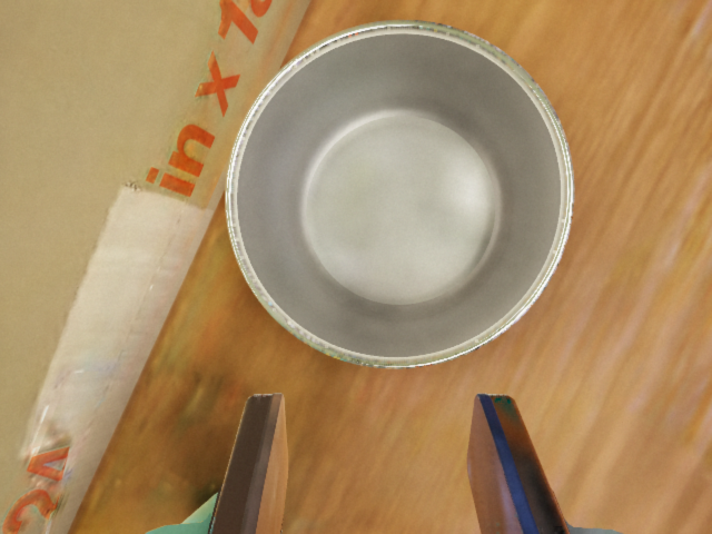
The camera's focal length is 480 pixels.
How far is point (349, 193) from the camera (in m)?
0.214
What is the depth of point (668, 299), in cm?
19.7
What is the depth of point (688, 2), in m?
0.196
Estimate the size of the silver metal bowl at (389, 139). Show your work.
Real size ≈ 12.0 cm
Edge pixels: (274, 319), (524, 69)
Size in pixels = √((524 - 274)² + (319 - 69)²) = 354 px
